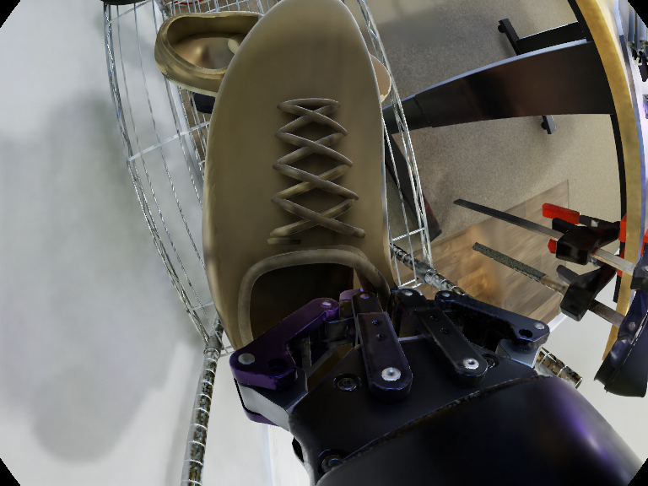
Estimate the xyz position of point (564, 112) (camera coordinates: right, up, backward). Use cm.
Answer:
(31.0, 16.8, -21.6)

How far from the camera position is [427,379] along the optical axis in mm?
71

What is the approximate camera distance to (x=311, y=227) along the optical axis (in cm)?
11.2

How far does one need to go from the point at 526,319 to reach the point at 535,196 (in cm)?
158.9

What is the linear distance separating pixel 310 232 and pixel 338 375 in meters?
0.059

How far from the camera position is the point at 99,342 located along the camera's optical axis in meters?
0.190

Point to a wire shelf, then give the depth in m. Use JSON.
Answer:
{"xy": [198, 413], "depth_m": 0.247}

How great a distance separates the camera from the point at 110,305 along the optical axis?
23.0 centimetres

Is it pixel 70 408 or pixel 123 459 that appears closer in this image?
pixel 70 408

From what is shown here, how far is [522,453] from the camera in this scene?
0.021m

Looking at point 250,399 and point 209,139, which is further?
point 209,139

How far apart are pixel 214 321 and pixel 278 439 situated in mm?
383

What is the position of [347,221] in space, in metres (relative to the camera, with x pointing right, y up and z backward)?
(0.010, 0.009, -0.112)

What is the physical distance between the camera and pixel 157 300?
1.108ft

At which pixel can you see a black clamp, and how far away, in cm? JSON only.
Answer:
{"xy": [590, 283], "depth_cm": 23.0}

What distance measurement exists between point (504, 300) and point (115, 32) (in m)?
1.993

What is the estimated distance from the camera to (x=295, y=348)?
0.309 ft

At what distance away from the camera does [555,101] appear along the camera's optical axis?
219mm

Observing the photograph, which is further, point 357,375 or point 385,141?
point 385,141
